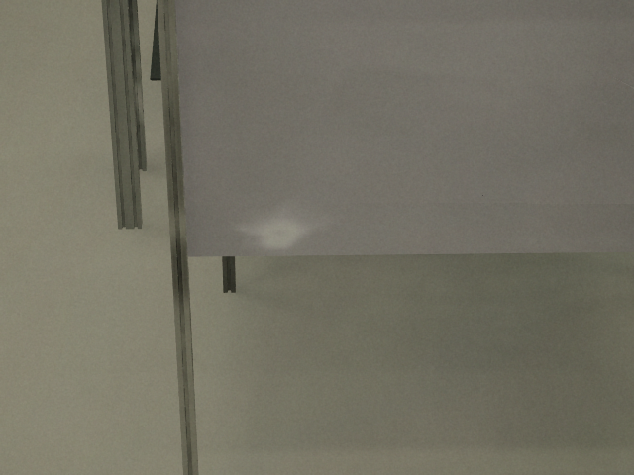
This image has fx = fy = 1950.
The camera's distance to the surface at (132, 107) is greater than its distance to the surface at (175, 196) by 3.7 feet.
Looking through the camera, the surface at (140, 74) is about 16.2 feet away.
In this image, the surface at (137, 34) is behind the surface at (173, 211) by roughly 4.3 feet.
In this image, the depth of the surface at (173, 48) is roughly 11.0 feet.
Relative to the camera, the surface at (185, 298) sits at a depth of 12.1 feet.
